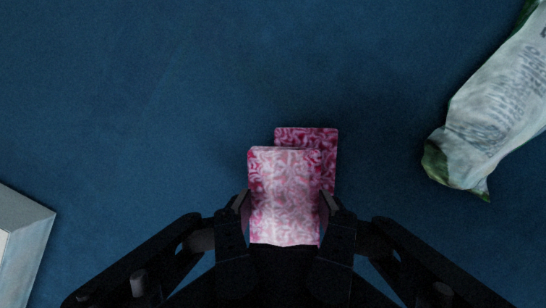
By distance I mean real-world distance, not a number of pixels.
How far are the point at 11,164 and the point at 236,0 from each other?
307 mm
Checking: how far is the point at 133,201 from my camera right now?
205 mm
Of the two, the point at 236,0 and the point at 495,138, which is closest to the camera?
the point at 495,138
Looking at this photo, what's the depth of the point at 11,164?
208 mm
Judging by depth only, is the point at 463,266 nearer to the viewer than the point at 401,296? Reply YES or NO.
NO
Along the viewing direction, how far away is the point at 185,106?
179 mm
